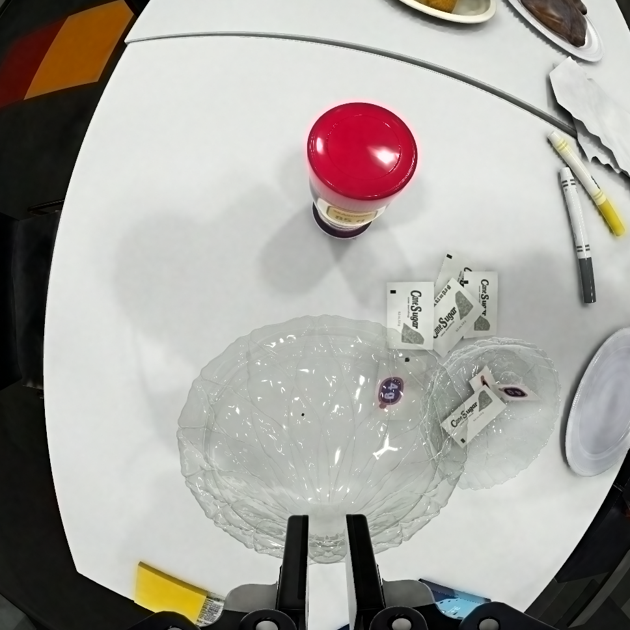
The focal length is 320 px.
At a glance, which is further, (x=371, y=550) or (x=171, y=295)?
(x=171, y=295)

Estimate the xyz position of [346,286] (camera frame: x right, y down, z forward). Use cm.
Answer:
(2.5, -2.2, 25.1)

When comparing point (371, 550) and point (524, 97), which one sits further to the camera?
point (524, 97)

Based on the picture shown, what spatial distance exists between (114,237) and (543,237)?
40.2cm

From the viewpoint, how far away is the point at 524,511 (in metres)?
0.272

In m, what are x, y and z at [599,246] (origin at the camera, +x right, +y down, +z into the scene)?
(0.308, -0.073, 0.243)

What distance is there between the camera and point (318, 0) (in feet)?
0.731

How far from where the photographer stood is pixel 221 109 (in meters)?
0.237

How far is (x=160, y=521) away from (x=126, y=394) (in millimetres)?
155

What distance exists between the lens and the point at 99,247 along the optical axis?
0.818 feet

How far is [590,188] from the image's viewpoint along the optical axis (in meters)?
0.227

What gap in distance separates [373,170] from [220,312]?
17.4 centimetres

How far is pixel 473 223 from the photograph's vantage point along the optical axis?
245 millimetres

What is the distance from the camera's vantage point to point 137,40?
0.746ft

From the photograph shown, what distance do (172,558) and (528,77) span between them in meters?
0.690

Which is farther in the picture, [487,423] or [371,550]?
[487,423]

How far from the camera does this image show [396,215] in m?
0.245
